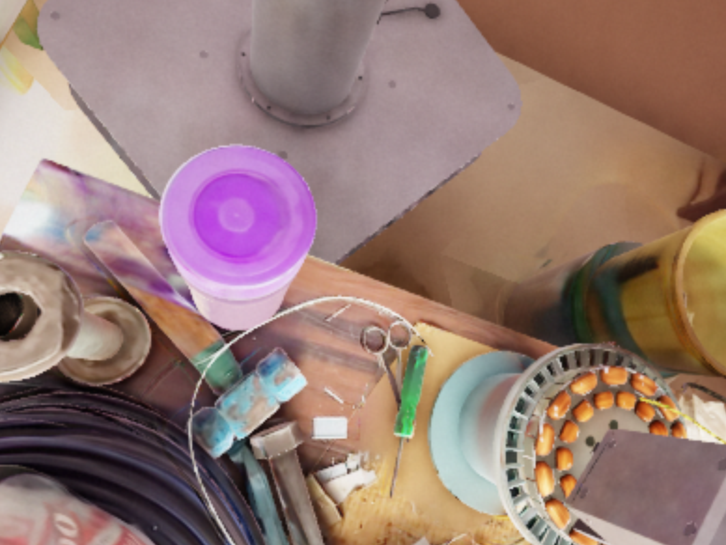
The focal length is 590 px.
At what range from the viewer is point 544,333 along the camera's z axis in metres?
1.16

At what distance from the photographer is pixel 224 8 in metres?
0.93

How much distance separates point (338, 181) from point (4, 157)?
720 mm

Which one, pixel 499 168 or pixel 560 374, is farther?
pixel 499 168

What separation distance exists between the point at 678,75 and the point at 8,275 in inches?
70.48

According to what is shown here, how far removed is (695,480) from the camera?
207mm

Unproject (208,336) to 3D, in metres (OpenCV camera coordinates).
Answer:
(-0.123, 0.052, 0.501)

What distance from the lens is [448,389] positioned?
0.55m

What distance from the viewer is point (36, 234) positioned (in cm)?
51.9

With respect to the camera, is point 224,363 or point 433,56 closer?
point 224,363

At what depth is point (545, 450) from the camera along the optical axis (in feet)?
1.21

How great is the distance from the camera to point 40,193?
524mm

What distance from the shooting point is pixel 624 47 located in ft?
5.19

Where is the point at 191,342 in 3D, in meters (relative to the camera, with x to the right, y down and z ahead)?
(-0.135, 0.056, 0.498)

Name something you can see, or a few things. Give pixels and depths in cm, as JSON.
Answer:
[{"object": "dark blue cable coil", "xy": [66, 435], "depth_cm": 43.4}, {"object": "yellow bucket", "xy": [691, 316], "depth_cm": 106.8}]

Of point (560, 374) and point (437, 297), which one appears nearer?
point (560, 374)

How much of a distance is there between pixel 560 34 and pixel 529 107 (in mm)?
251

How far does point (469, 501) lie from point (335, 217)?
1.621 ft
